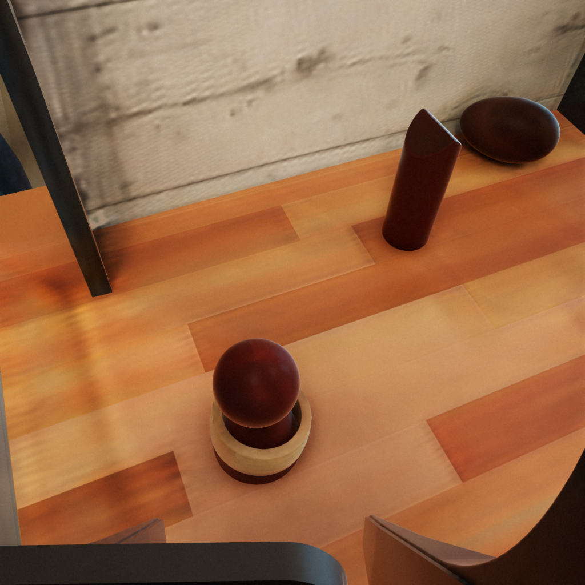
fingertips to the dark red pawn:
left by 7 mm, up by 22 mm, forward by 45 mm
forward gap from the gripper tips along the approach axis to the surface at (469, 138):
244 mm
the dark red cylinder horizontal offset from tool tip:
right by 74 mm
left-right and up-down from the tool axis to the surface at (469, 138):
right by 126 mm, up by 55 mm
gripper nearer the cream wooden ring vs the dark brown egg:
the cream wooden ring
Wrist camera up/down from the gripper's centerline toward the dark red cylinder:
up
